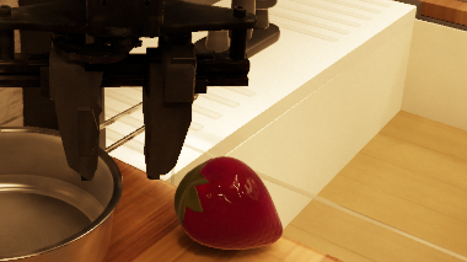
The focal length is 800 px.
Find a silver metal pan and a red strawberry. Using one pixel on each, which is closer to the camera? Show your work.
Silver metal pan: pixel (7, 218), depth ≈ 35.4 cm
Red strawberry: pixel (231, 217), depth ≈ 31.4 cm
Comparison: 31.4 < 35.4
Answer: red strawberry
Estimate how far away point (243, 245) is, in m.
0.325
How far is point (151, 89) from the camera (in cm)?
29.9
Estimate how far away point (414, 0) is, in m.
0.629
